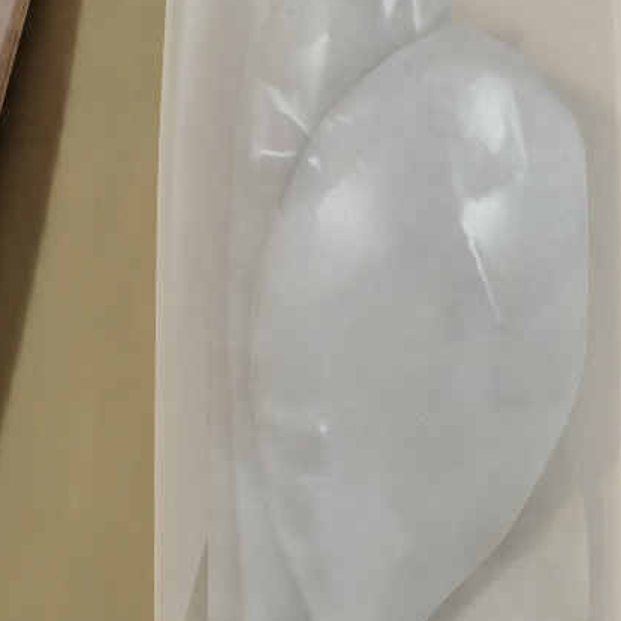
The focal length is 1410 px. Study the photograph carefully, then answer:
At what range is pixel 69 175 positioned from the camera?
14.6 cm

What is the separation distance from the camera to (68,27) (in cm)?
14.4

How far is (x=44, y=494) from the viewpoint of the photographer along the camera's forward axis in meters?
0.151

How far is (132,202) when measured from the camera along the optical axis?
147 millimetres

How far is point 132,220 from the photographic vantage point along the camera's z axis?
0.147 m
